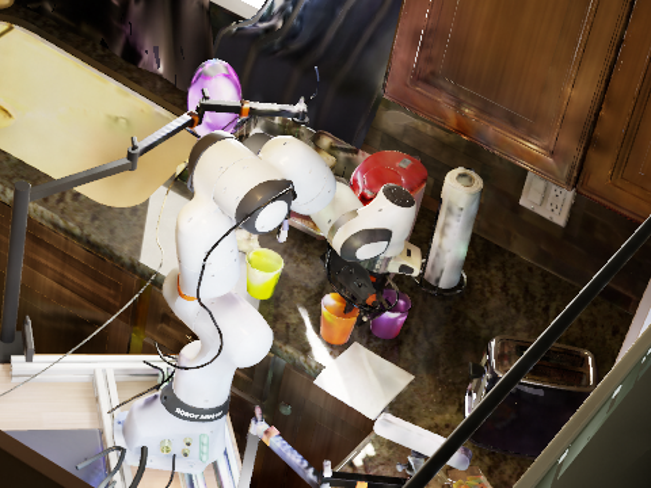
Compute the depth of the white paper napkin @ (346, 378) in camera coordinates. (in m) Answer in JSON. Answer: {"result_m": 3.98}
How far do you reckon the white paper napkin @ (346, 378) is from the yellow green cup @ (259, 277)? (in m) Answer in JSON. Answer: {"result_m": 0.29}
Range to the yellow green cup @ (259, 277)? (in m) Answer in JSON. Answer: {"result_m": 4.08}
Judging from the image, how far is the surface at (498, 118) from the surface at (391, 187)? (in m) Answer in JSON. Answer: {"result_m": 0.25}
